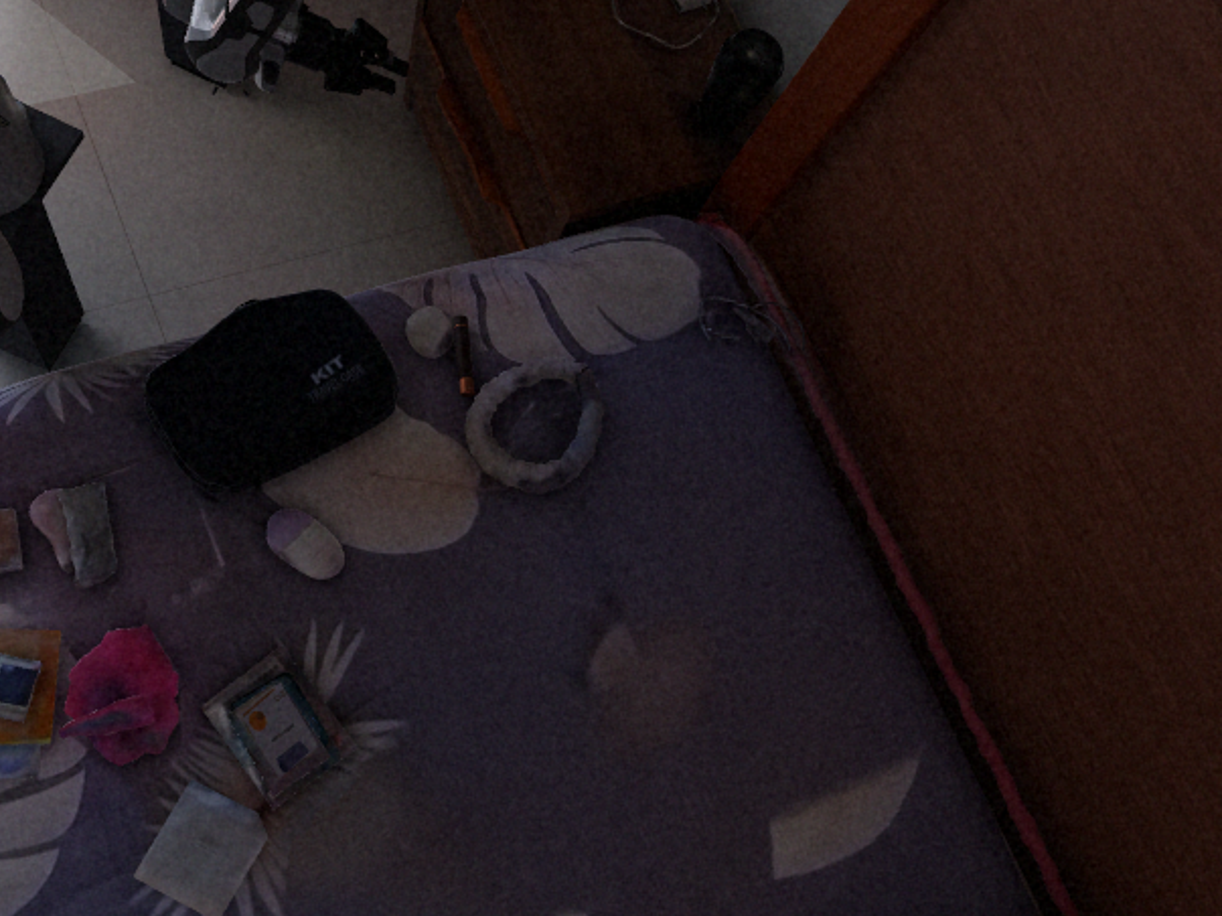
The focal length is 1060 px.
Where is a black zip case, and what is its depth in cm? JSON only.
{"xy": [232, 438], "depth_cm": 115.9}
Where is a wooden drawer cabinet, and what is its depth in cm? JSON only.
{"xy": [430, 61], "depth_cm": 171.2}
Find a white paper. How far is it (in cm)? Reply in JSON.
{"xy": [211, 835], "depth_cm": 111.2}
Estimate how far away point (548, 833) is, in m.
1.181
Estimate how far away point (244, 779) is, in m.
1.139
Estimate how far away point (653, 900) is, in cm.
118.0
